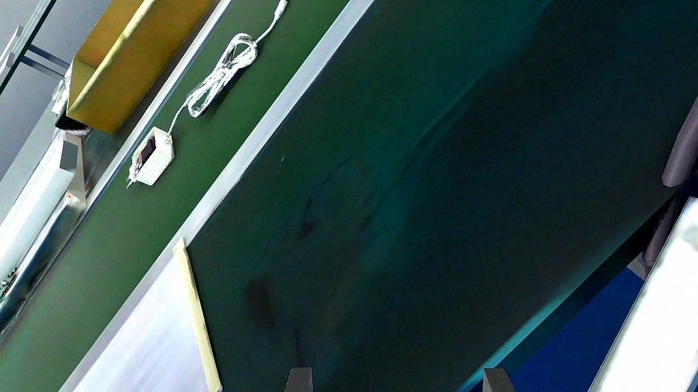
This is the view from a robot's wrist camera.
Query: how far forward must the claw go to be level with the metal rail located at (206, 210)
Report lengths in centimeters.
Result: 32.3 cm.
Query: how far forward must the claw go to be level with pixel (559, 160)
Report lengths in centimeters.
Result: 10.6 cm.
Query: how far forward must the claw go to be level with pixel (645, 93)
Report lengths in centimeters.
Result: 10.0 cm.
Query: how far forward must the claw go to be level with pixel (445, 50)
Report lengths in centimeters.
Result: 21.9 cm.
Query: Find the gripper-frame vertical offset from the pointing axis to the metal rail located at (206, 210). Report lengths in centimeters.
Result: 3.7 cm down.
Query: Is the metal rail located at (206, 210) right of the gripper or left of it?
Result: Left.
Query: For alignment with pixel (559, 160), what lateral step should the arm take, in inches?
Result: 3.7 in right.
